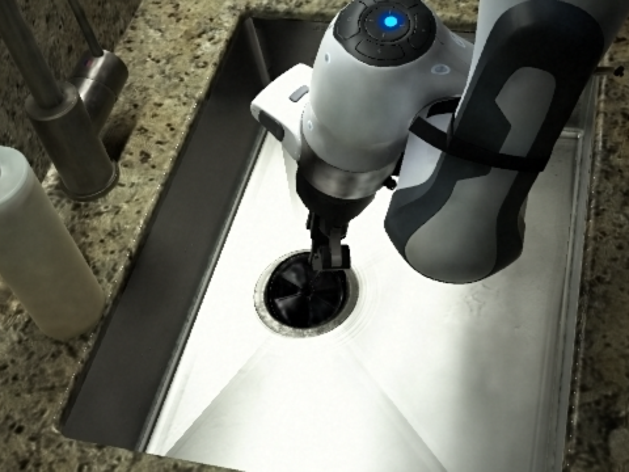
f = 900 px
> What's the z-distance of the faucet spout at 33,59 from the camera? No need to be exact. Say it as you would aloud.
Seventy-four centimetres
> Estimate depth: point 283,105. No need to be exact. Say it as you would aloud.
Seventy-five centimetres
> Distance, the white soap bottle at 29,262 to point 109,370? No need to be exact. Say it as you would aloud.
Sixteen centimetres
